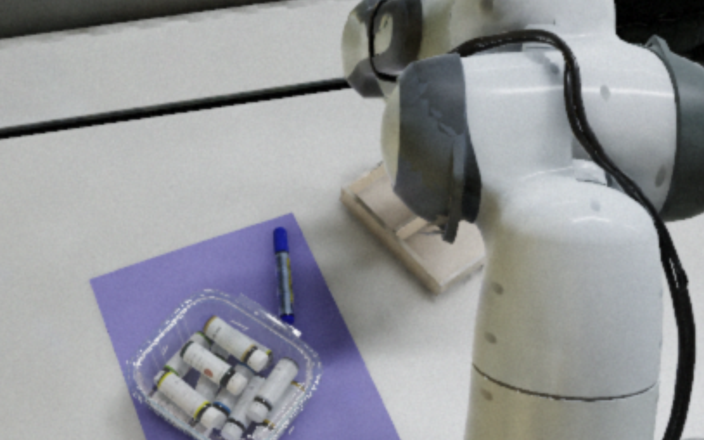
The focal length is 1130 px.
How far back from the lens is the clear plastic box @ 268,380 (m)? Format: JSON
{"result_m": 1.19}
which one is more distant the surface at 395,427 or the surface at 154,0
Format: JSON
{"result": "surface at 154,0"}
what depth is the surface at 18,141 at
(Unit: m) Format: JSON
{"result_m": 1.43}
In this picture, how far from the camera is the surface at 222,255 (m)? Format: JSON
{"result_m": 1.35}
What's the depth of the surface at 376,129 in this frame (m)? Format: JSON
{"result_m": 1.48}
